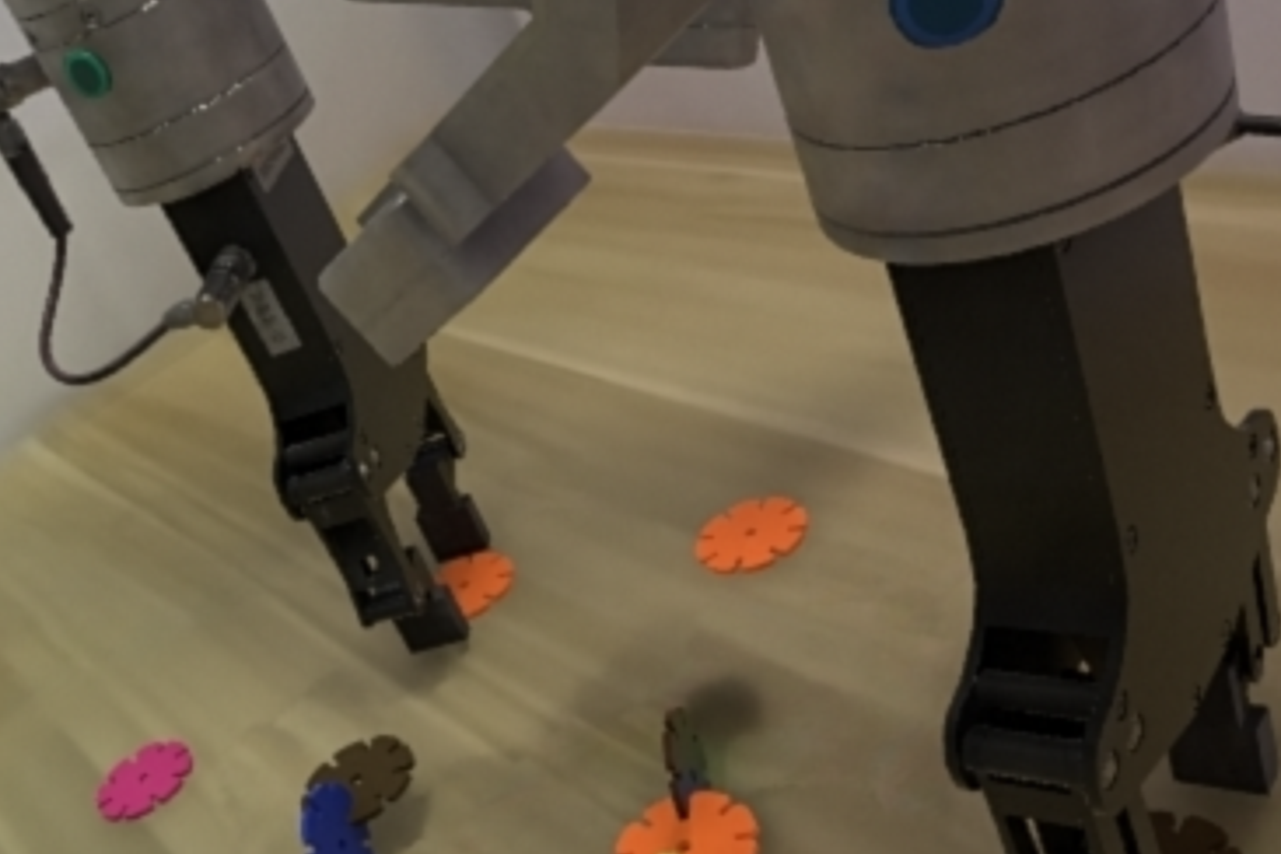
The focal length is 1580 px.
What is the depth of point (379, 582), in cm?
43.8
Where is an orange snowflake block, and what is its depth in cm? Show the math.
Pixel: (722, 820)
Edges: (616, 848), (759, 848)
Size in pixels = 759 - 616 = 143 px
True size ~ 3.3 cm
Depth = focal length * true size / size in pixels = 1580 * 3.3 / 143 = 36.5 cm
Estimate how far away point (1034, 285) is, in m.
0.211
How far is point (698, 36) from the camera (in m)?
0.352
